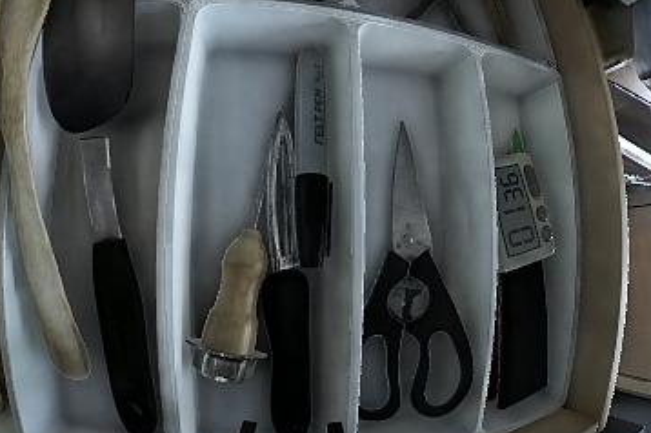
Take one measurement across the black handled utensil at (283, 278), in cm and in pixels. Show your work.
Physical size ≈ 2.4 cm
Edge pixels: (263, 278), (306, 278)
Apparent size = 306 - 263 = 43 px
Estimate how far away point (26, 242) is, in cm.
14.1
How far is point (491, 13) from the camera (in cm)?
27.8
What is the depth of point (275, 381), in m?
0.18
